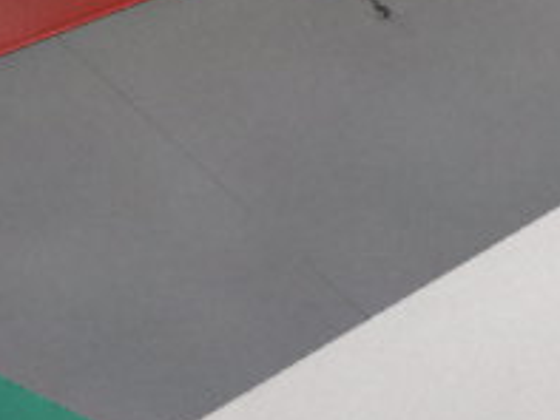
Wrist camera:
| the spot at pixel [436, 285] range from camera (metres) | 0.56 |
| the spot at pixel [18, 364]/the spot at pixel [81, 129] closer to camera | spot at pixel [18, 364] |
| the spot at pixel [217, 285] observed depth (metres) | 1.75 |
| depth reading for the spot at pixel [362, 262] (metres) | 1.76 |
